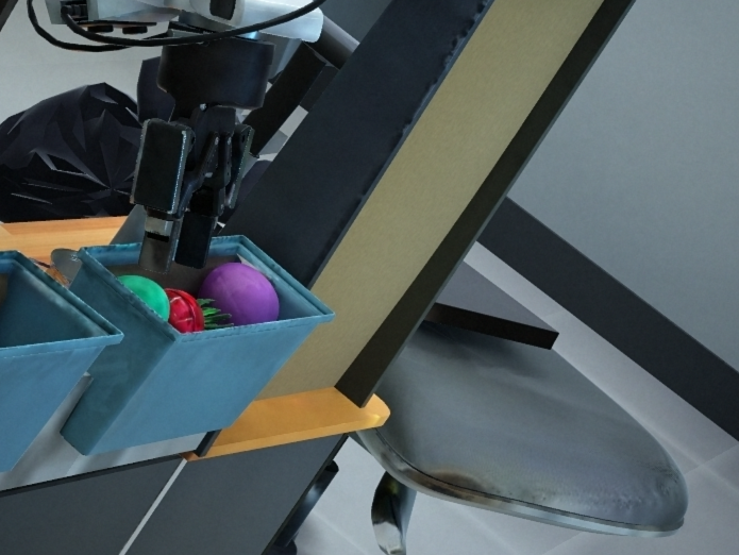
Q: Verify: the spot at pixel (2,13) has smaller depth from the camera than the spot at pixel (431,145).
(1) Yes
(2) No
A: 1
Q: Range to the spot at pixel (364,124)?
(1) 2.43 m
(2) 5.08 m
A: 1
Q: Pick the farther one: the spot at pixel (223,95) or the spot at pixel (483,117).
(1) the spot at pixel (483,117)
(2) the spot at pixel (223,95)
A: 1
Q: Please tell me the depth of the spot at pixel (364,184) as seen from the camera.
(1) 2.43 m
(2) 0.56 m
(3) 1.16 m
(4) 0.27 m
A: 1
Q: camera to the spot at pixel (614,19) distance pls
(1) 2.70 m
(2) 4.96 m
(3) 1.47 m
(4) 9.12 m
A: 1
